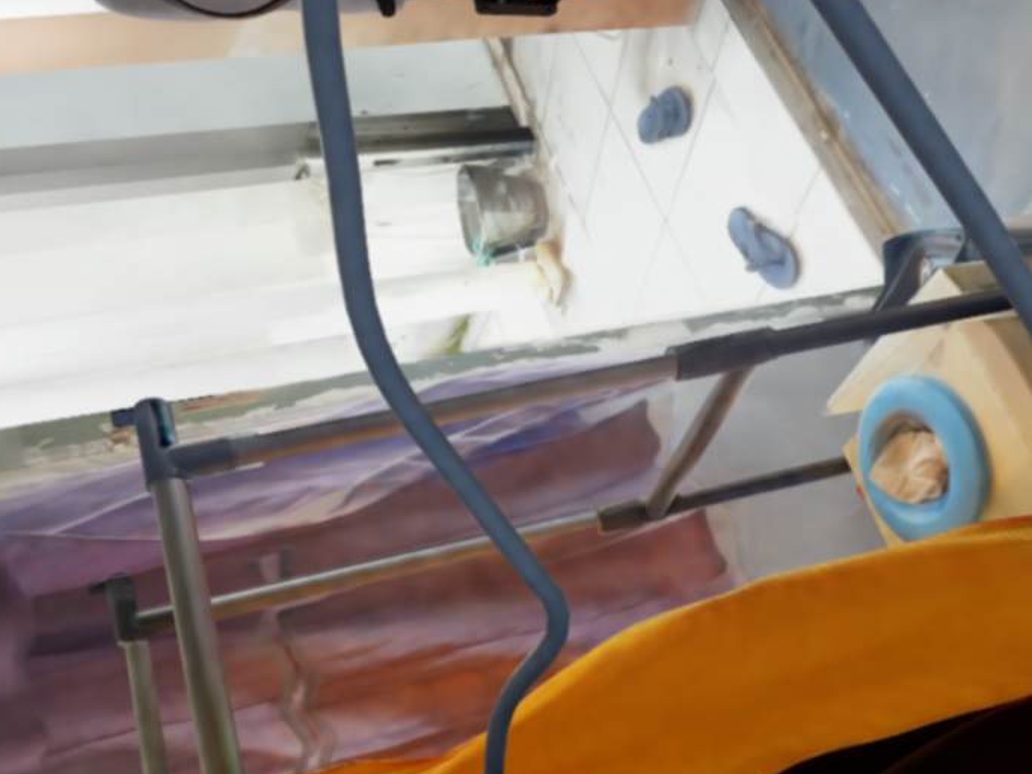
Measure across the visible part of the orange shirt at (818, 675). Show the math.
Actual span: about 10.3 cm
Edges: (783, 571), (843, 748)
Span in pixels = sqrt((843 - 783)^2 + (748 - 571)^2) = 187 px
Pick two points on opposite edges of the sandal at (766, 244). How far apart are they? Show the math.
Actual span: about 9.6 cm
Edges: (748, 271), (777, 229)
Span in pixels = sqrt((777 - 748)^2 + (271 - 229)^2) = 51 px
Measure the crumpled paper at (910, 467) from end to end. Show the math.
Actual span: about 7.1 cm
Edges: (886, 443), (938, 495)
Span in pixels = sqrt((938 - 886)^2 + (495 - 443)^2) = 74 px
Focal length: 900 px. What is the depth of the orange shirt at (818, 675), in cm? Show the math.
Depth = focal length * actual span / span in pixels = 900 * 10.3 / 187 = 49.6 cm
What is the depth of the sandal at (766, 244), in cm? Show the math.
Depth = focal length * actual span / span in pixels = 900 * 9.6 / 51 = 169.4 cm
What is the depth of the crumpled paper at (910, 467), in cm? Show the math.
Depth = focal length * actual span / span in pixels = 900 * 7.1 / 74 = 86.4 cm
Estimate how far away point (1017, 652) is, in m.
0.498
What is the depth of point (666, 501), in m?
0.882
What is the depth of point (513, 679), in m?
0.098
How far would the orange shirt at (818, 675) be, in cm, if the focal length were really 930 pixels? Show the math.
Depth = focal length * actual span / span in pixels = 930 * 10.3 / 187 = 51.2 cm
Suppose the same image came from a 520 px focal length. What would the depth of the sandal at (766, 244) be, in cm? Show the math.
Depth = focal length * actual span / span in pixels = 520 * 9.6 / 51 = 97.9 cm
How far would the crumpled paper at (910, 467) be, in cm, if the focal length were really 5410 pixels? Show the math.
Depth = focal length * actual span / span in pixels = 5410 * 7.1 / 74 = 519.1 cm
